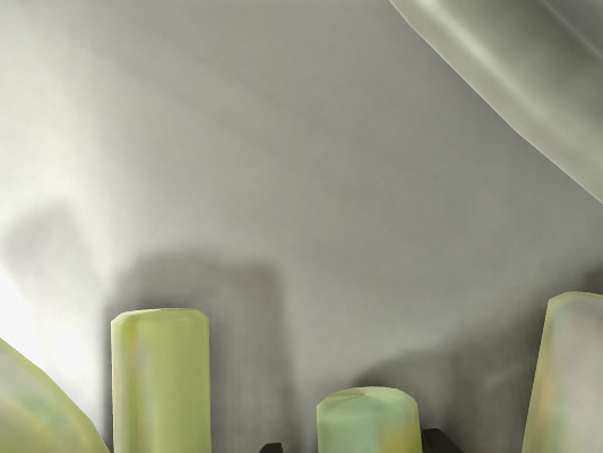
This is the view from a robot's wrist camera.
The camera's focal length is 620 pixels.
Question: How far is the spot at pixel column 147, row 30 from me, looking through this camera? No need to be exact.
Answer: 11 cm

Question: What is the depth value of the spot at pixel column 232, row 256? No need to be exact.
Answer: 11 cm

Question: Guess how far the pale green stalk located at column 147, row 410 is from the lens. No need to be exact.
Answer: 10 cm

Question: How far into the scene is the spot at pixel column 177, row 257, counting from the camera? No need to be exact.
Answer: 12 cm

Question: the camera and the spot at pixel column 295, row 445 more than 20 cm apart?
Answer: no

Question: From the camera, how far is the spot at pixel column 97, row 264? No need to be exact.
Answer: 12 cm

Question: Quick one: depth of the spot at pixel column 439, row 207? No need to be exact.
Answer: 11 cm

